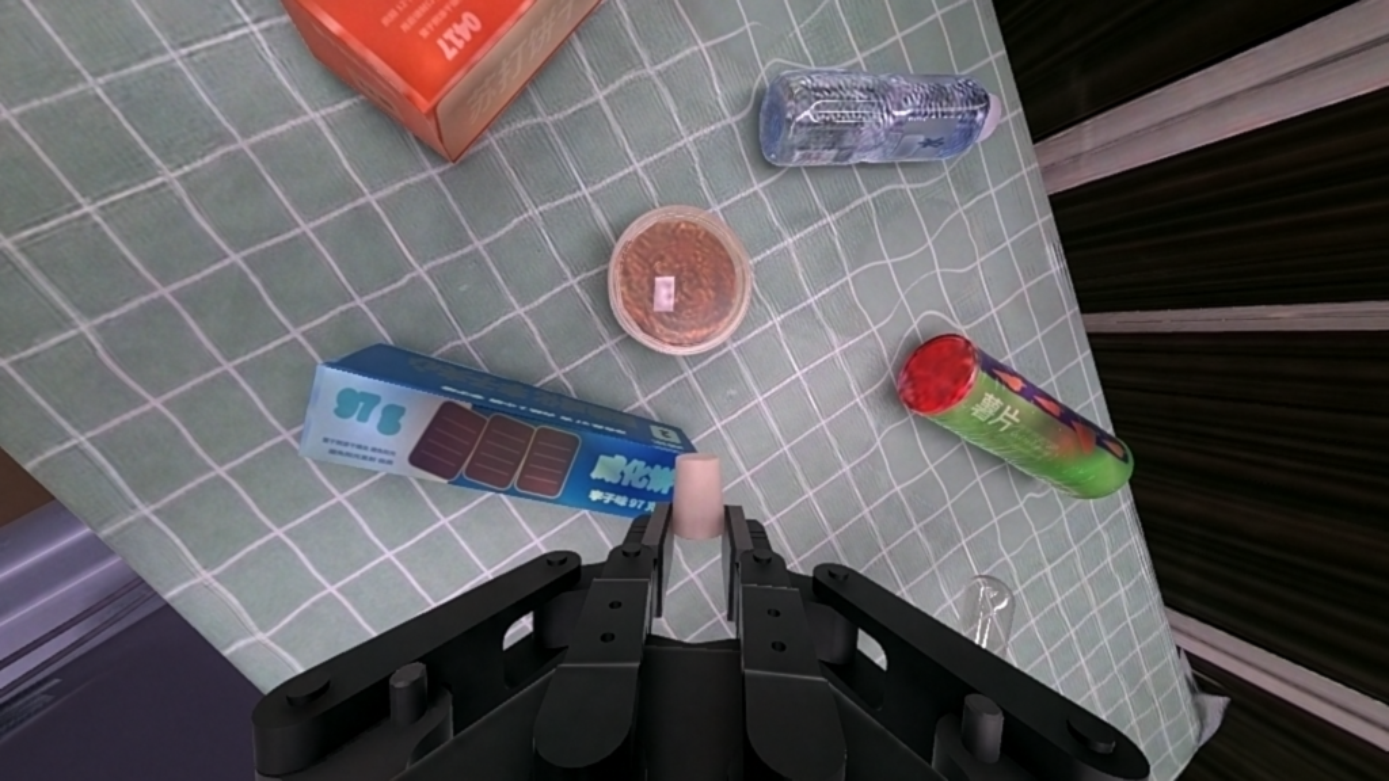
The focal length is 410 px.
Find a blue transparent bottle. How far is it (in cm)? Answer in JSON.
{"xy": [868, 103], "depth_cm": 25.3}
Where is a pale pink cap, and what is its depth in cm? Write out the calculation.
Location: (703, 468)
Edge pixels: (697, 452), (697, 539)
Size in the image = 539 - 452 = 87 px
Physical size ≈ 2.9 cm
Depth = focal length × physical size / size in the image = 410 × 2.9 / 87 = 13.7 cm
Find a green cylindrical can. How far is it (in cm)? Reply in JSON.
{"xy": [939, 377], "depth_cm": 31.1}
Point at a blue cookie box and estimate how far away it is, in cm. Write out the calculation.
Location: (600, 463)
Edge pixels: (490, 492), (511, 379)
Size in the image = √((511 - 490)² + (492 - 379)²) = 115 px
Physical size ≈ 7.2 cm
Depth = focal length × physical size / size in the image = 410 × 7.2 / 115 = 25.7 cm
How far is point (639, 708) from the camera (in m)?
0.063
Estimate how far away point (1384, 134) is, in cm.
32.9
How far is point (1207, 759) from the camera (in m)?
0.582
